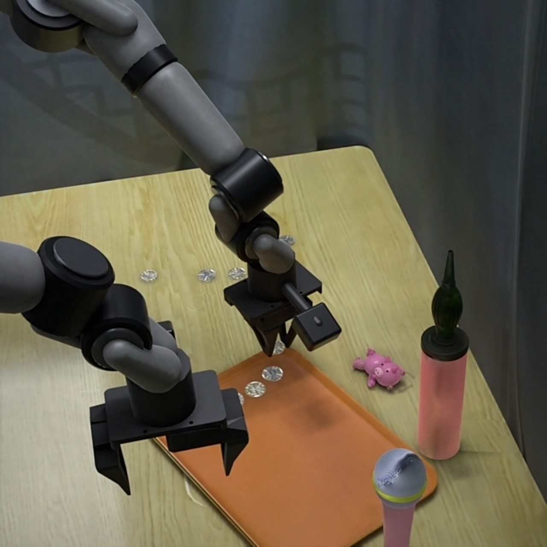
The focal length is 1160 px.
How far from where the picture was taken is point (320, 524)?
1239mm

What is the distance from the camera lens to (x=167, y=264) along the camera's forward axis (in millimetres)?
1610

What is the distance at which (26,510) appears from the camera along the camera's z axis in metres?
1.275

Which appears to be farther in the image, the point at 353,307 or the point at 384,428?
the point at 353,307

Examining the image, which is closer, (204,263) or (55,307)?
(55,307)

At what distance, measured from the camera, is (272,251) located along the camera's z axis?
4.142ft

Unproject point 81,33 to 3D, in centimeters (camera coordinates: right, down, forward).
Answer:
(-20.6, -25.7, 124.2)

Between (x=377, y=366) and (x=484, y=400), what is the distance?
13.3 centimetres

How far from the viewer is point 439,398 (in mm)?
1246

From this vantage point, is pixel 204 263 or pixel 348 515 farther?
pixel 204 263

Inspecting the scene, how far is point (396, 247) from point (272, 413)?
14.32 inches

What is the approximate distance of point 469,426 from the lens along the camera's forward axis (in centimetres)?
134.4

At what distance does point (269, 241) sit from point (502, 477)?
367 mm

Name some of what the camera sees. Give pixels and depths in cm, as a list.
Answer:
- pink balloon pump (447, 384): 123.2 cm
- pink toy microphone (399, 492): 106.9 cm
- pink pig toy (381, 371): 138.5 cm

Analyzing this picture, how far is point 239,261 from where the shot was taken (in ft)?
5.274

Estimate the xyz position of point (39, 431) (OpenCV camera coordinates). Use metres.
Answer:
(-0.276, 0.187, 1.367)

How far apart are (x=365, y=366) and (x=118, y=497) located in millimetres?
338

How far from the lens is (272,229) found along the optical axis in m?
1.266
